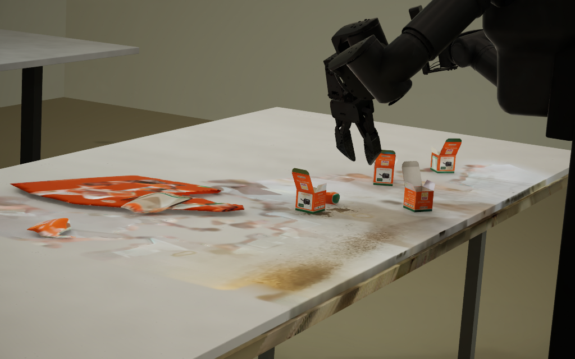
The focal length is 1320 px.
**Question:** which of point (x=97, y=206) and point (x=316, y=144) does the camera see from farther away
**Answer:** point (x=316, y=144)

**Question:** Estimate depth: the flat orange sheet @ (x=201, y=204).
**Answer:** around 9.4 feet

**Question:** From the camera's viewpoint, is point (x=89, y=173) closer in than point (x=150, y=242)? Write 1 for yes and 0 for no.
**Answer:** 0

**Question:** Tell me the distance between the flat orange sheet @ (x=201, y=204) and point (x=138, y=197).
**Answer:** around 0.5 feet

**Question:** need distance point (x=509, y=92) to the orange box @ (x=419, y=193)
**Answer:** around 1.1 feet

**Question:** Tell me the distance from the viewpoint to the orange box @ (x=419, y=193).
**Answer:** around 9.8 feet

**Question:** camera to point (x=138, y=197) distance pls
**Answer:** around 9.3 feet

